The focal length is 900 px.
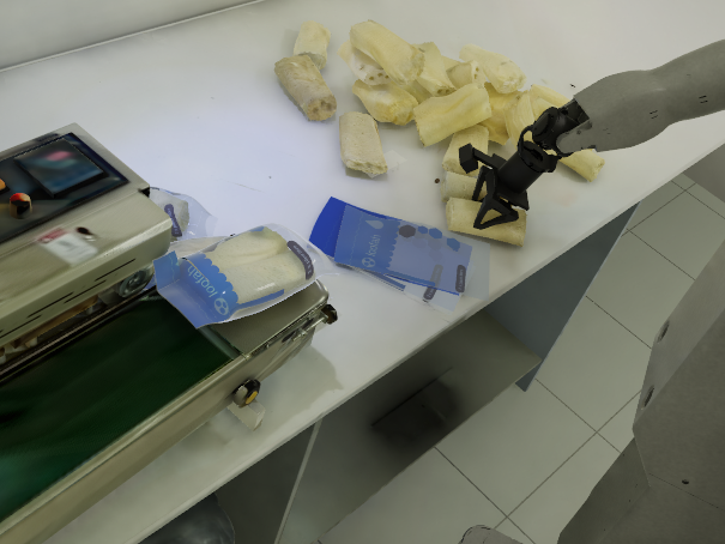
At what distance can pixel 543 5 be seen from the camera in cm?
225.0

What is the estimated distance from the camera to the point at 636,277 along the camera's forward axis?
9.469 ft

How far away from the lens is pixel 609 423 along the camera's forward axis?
95.71 inches

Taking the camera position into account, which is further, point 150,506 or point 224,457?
point 224,457

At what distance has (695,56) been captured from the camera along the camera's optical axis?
4.525 feet

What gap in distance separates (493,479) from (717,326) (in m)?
1.375

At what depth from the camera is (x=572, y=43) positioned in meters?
2.146

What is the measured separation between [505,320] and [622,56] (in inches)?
28.57

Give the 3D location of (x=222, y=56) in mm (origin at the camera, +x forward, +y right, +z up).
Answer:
(1769, -276, 423)

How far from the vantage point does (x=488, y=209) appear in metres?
1.496

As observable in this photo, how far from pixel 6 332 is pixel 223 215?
56.7 centimetres

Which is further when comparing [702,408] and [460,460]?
[460,460]

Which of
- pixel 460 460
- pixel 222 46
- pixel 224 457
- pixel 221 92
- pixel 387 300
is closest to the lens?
pixel 224 457

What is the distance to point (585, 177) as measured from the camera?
1.763 m

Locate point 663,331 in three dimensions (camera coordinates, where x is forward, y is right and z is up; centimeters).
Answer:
(115.2, 38.5, -7.6)

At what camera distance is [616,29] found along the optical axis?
2253mm

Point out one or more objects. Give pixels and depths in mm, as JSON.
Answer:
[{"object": "filled plastic bag", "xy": [281, 264], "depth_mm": 1115}, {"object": "tan cylindrical chunk", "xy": [304, 71], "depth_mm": 1701}, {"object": "blue plastic bag", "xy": [410, 248], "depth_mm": 1495}]

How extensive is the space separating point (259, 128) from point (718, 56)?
30.76 inches
